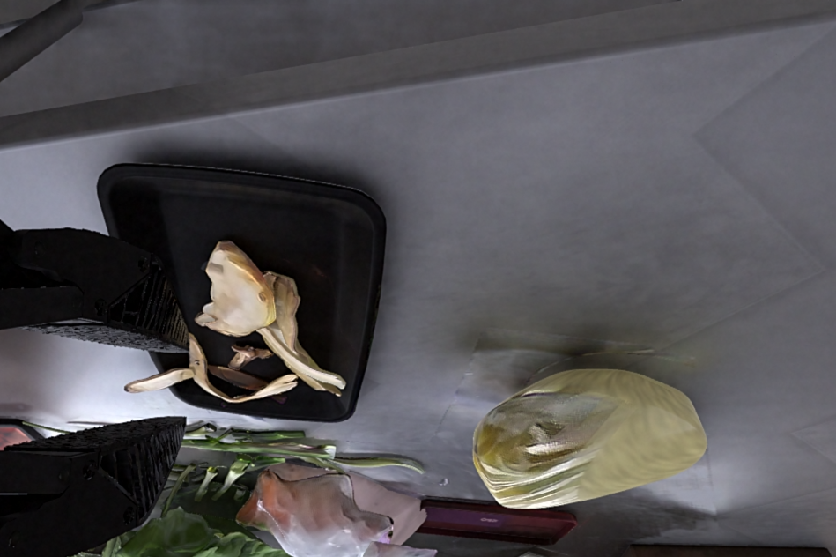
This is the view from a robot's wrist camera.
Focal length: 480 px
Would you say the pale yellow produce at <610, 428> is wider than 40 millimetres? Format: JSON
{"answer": true}
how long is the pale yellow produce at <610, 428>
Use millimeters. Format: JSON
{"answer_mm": 156}
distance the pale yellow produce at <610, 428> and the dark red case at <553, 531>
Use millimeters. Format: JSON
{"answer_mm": 312}
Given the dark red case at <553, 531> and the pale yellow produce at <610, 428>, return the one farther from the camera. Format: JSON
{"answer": "dark red case"}
